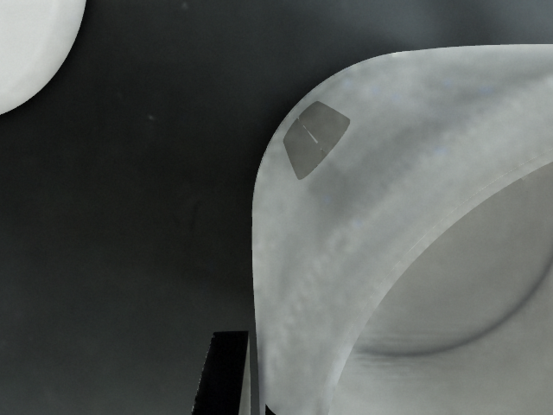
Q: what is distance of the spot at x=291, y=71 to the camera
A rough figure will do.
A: 21 cm.
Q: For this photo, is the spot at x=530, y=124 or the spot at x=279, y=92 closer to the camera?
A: The spot at x=530, y=124.
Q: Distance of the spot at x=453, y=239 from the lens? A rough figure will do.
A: 21 cm.
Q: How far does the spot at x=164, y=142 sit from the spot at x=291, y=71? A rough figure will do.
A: 6 cm.
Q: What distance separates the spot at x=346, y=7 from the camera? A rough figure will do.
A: 21 cm.
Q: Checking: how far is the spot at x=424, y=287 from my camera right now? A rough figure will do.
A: 21 cm.
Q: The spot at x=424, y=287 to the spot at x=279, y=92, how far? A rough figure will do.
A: 11 cm.
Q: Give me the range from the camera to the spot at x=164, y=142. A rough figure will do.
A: 22 cm.
